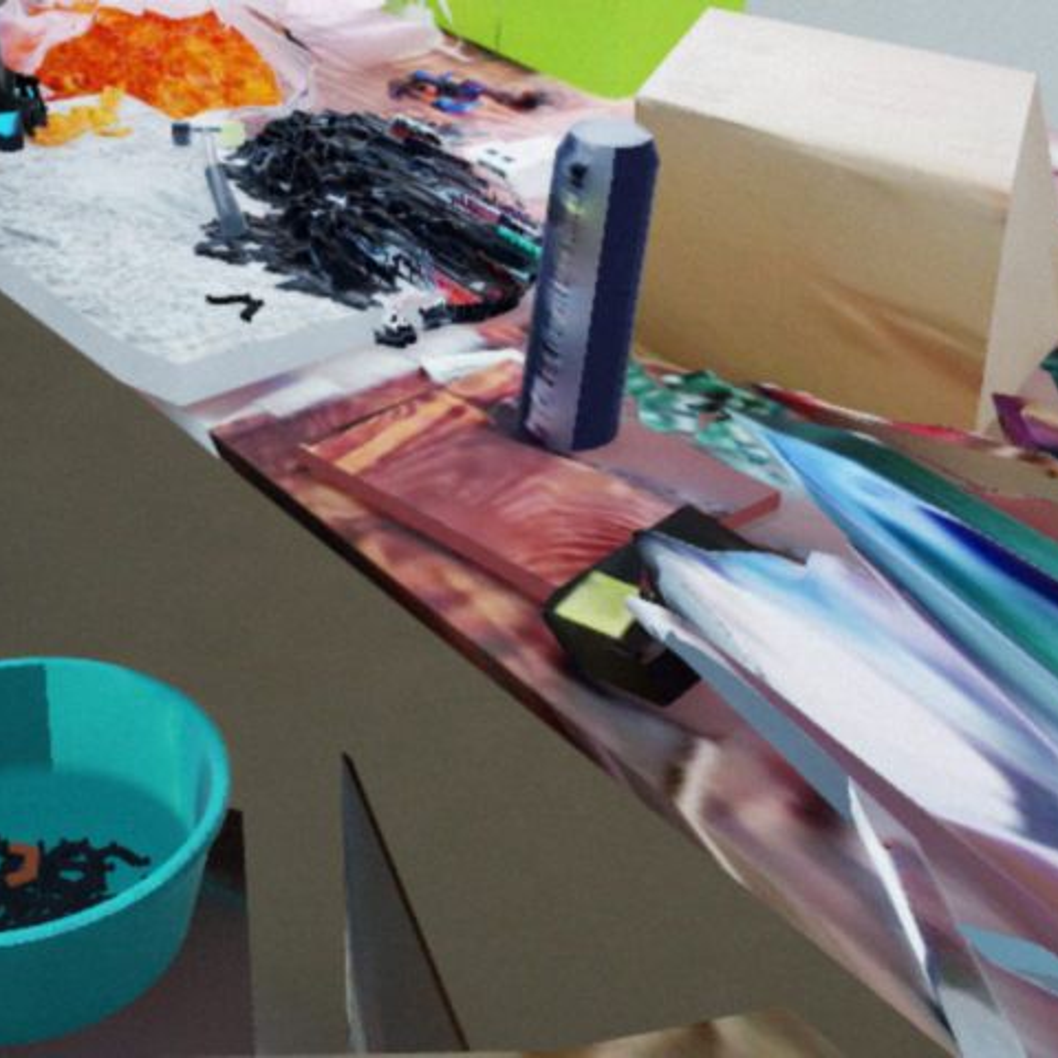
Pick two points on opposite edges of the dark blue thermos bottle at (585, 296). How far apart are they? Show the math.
Real size ≈ 7.5 cm
Edges: (535, 290), (636, 304)
Apparent size = √((636 − 535)² + (304 − 290)²) = 102 px
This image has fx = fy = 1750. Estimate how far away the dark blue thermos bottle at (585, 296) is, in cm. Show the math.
Depth = focal length × real size ÷ apparent size = 1750 × 7.5 ÷ 102 = 128.7 cm
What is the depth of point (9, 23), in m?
1.916
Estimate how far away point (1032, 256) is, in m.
1.489
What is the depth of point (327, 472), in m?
1.295
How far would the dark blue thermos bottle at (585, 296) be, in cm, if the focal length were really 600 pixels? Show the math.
Depth = focal length × real size ÷ apparent size = 600 × 7.5 ÷ 102 = 44.1 cm
